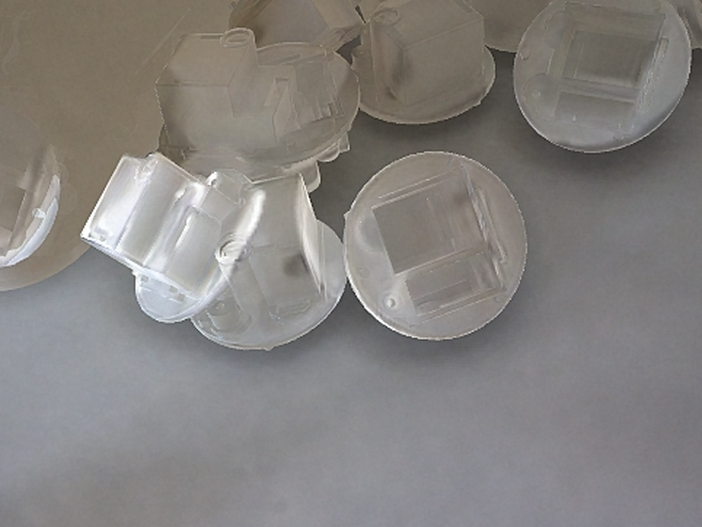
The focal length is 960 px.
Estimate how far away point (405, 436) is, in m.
0.150
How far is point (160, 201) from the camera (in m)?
0.160
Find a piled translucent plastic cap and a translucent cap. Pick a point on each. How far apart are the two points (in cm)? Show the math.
Piled translucent plastic cap: at (398, 64), depth ≈ 18.4 cm
Translucent cap: at (610, 31), depth ≈ 18.1 cm
Offset in the image plane ≈ 4.0 cm
Depth offset = 18.4 - 18.1 = 0.3 cm
Distance = sqrt(offset in the image plane^2 + depth offset^2) = sqrt(4.0^2 + 0.3^2) = 4.0 cm
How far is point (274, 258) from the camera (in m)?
0.152
